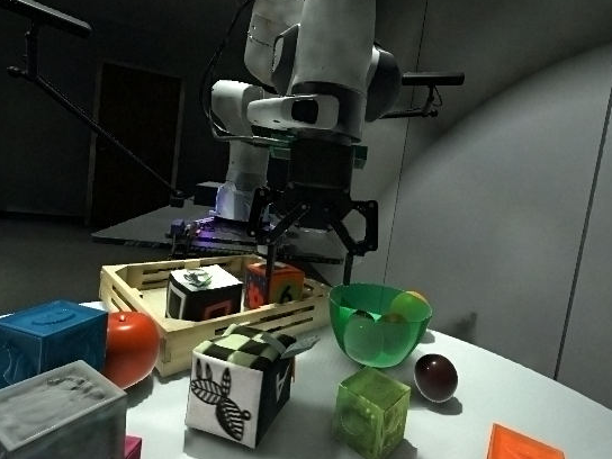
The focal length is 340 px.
- the grey cube at pixel (64, 411) depth estimate: 20.7cm
- the small light green block at pixel (369, 414) z-depth: 31.8cm
- camera-nearest of the green bowl at pixel (399, 343) and the surface at (548, 50): the green bowl at pixel (399, 343)
- sensor-to-surface at (507, 170) distance: 132.4cm
